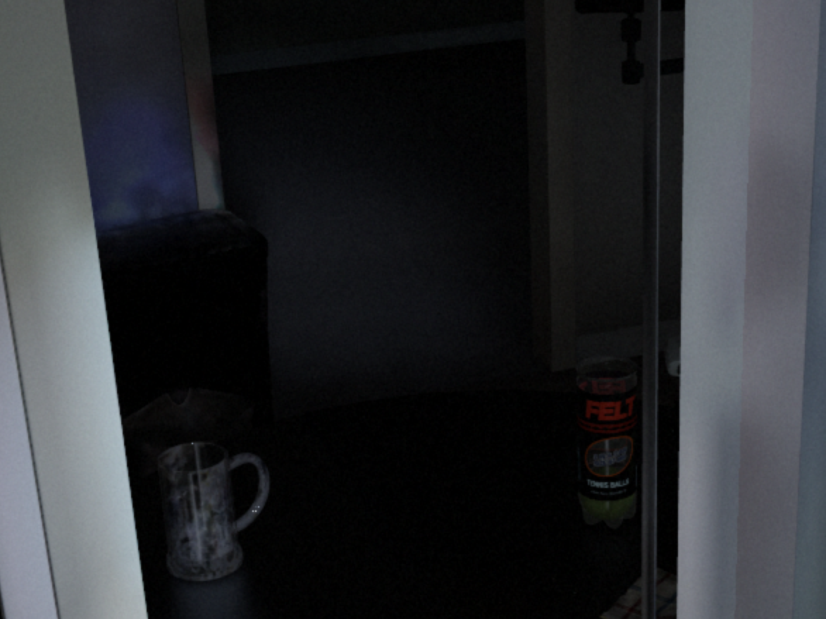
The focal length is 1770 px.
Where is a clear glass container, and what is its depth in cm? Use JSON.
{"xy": [205, 544], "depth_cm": 215.6}
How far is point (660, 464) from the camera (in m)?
2.427
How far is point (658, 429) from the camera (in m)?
2.530
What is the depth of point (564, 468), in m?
2.425
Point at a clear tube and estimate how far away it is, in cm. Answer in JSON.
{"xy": [615, 450], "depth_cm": 220.5}
